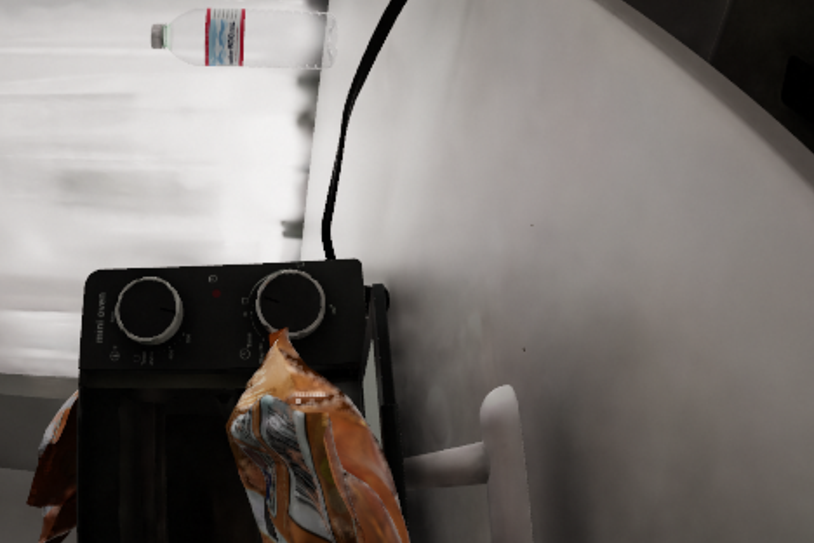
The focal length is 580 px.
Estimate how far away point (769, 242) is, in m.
0.092
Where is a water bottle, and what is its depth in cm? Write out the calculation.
Location: (197, 28)
Opposite edges: (161, 34), (337, 41)
Size in the image = sqrt((337 - 161)^2 + (41 - 34)^2) = 176 px
Actual size ≈ 18.1 cm
Distance = focal length * actual size / size in the image = 580 * 18.1 / 176 = 59.6 cm
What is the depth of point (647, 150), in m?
0.133
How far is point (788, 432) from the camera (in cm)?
8.1
